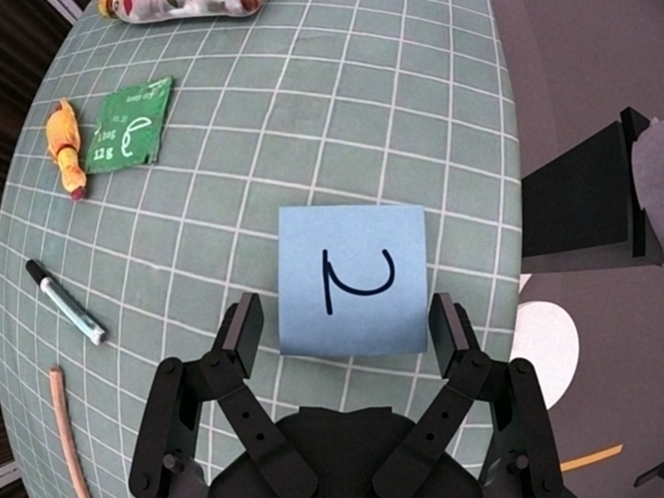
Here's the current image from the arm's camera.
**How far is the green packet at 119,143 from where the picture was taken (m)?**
I'd say 0.213 m.

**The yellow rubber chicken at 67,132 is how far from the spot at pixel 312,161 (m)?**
It's about 0.246 m.

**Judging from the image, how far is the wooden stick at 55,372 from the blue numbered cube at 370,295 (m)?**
Approximately 0.315 m.

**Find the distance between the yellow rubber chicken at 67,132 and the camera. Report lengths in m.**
Around 0.195 m.

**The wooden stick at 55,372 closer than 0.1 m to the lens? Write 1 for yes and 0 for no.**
0

